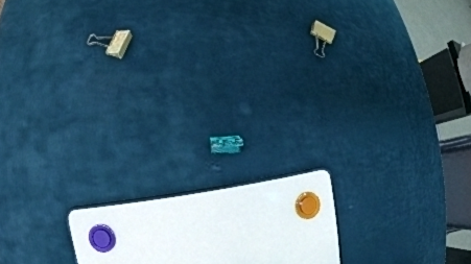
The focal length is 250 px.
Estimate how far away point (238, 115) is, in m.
0.267
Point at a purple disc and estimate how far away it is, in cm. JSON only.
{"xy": [96, 238], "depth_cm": 21.6}
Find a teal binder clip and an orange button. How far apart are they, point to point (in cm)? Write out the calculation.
Teal binder clip: pixel (216, 145), depth ≈ 24.2 cm
Orange button: pixel (310, 201), depth ≈ 25.5 cm
Offset across the image ≈ 11.8 cm
Depth offset = 25.5 − 24.2 = 1.3 cm
Straight-line distance = √(offset across the image² + depth offset²) = √(11.8² + 1.3²) = 11.9 cm
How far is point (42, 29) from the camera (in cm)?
24.3
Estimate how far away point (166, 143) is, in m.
0.252
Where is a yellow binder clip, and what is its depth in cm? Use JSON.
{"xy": [116, 45], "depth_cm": 24.4}
